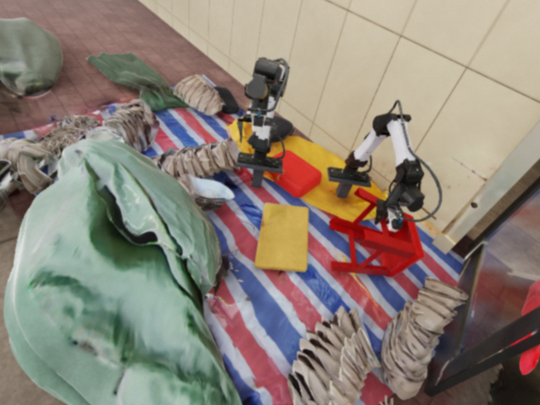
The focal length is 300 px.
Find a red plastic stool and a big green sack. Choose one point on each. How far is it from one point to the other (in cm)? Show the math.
Red plastic stool: at (407, 254), depth ~ 119.6 cm
Big green sack: at (142, 190), depth ~ 94.3 cm
Gap across the image ~ 95.4 cm
Depth gap = 119.6 - 94.3 = 25.3 cm
Total distance = sqrt(gap across the image**2 + depth gap**2) = sqrt(95.4**2 + 25.3**2) = 98.7 cm
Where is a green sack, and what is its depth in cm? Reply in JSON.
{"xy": [37, 84], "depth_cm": 170.3}
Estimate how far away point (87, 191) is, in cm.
88.4
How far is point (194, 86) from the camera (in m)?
1.920
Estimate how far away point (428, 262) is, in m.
1.451
